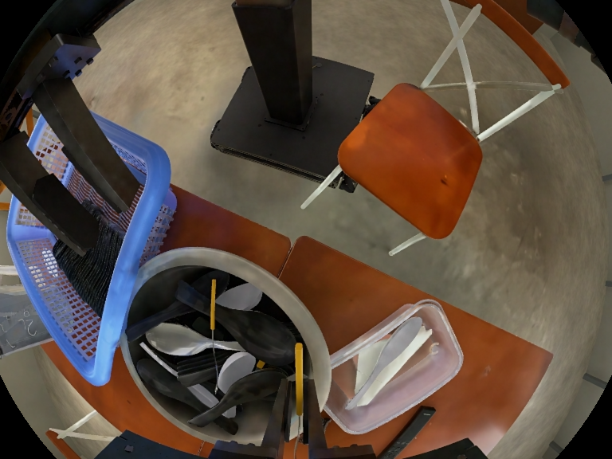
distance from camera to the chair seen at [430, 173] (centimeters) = 63
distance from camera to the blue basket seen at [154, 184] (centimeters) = 19
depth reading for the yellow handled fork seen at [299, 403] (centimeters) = 12
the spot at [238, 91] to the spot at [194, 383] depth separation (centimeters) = 66
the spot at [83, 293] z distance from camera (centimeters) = 26
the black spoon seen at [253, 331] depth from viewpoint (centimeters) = 22
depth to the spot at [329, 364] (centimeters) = 20
